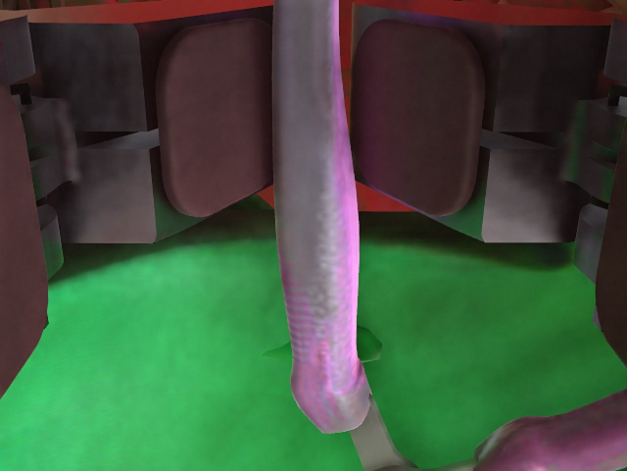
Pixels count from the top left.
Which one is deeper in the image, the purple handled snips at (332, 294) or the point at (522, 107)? the purple handled snips at (332, 294)
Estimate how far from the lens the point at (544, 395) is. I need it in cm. around 17.5 centimetres
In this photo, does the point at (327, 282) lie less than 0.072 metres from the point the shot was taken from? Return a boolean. false
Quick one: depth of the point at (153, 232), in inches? around 4.2 inches
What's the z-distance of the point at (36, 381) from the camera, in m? around 0.158 metres
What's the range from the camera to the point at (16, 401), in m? around 0.160 metres
